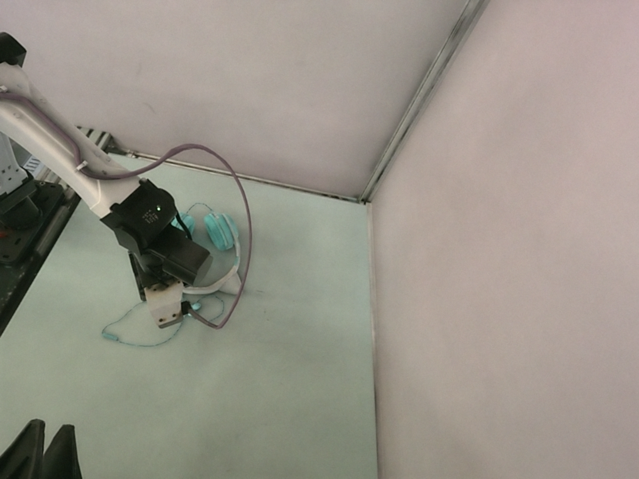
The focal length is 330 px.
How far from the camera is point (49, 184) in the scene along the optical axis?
0.731m

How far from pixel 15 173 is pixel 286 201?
1.800ft

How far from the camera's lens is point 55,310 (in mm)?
628

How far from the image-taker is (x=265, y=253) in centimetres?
80.6

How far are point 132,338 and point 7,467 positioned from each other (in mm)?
318

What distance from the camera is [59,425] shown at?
1.774 ft

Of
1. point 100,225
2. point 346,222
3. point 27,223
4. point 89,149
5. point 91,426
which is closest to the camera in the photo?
point 89,149

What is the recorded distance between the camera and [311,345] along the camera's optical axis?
0.714m

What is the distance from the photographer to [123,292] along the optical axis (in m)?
0.675

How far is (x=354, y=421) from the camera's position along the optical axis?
655 mm

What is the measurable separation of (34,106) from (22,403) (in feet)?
1.593

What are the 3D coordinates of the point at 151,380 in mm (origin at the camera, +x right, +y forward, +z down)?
(-308, 606, 258)

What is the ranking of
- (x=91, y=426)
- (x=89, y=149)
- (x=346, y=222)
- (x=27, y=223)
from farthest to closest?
(x=346, y=222), (x=27, y=223), (x=91, y=426), (x=89, y=149)

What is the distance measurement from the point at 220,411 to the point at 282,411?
0.114 m

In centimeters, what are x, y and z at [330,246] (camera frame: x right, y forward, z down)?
(2.9, 86.6, 1.8)

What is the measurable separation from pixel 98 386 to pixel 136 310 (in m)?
0.143

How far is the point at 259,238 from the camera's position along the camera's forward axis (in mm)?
823

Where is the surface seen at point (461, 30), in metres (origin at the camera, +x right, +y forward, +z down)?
(0.258, 0.601, -0.380)

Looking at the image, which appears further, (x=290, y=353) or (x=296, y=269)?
(x=296, y=269)

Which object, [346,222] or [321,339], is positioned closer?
[321,339]

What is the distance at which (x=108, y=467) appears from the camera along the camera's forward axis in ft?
1.733

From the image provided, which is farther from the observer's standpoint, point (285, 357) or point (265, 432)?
point (285, 357)

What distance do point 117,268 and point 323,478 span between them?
57.9 cm
